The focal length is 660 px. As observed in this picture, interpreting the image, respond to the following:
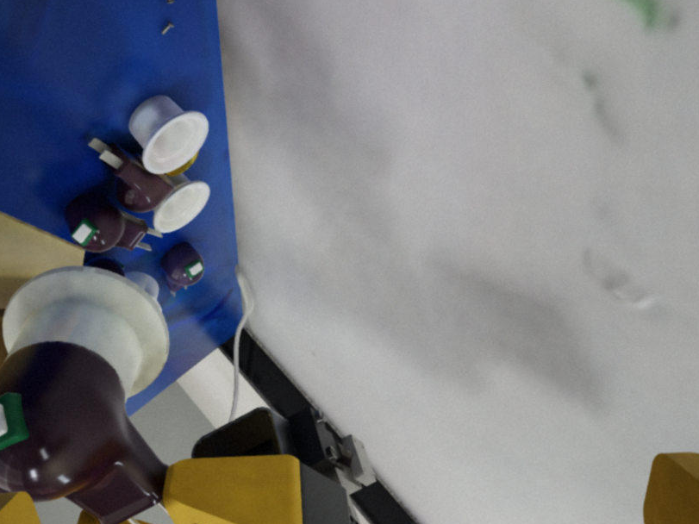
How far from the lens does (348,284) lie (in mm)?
503

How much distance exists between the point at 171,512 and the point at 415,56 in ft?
0.67

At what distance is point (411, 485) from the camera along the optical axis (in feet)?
2.38

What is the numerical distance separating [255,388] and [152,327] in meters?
0.69

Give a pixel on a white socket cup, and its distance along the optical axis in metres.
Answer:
(180, 128), 0.421 metres

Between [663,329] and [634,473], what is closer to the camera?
[663,329]

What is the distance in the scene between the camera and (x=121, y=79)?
0.37 metres

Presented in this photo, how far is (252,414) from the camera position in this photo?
27.8 cm

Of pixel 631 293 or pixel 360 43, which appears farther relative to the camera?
pixel 360 43

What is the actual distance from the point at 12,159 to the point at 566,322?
0.991 feet

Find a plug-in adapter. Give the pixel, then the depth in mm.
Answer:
(84, 449), 152 mm

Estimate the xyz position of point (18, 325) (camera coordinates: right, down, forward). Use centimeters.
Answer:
(-9.6, 1.8, 18.8)

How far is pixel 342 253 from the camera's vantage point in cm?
47.5

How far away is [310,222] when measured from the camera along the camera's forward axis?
0.48 meters

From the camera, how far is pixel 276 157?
46.0cm

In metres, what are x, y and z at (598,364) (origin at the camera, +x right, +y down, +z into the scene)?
(0.118, 0.049, 0.318)

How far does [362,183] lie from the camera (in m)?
0.39

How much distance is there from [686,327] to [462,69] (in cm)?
13.3

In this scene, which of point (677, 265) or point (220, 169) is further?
point (220, 169)
